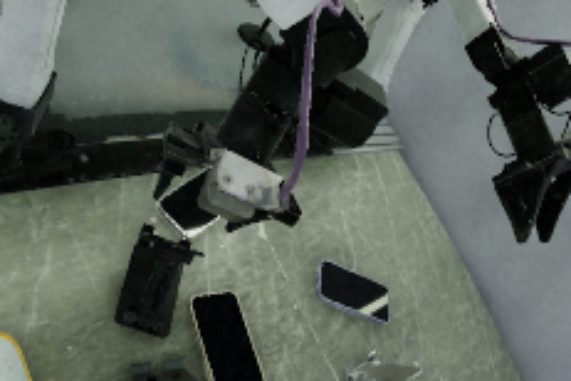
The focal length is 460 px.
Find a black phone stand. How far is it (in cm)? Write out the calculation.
Position in the image: (149, 263)
Edge pixels: (126, 271), (177, 292)
Apparent span = sqrt((177 - 126)^2 + (292 - 271)^2) = 55 px
True span ≈ 7.1 cm
Depth = focal length * true span / apparent span = 460 * 7.1 / 55 = 59.4 cm
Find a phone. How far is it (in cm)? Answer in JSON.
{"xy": [238, 362], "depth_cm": 56.4}
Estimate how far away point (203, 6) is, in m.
0.981
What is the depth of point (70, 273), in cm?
51.6
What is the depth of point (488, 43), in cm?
54.8
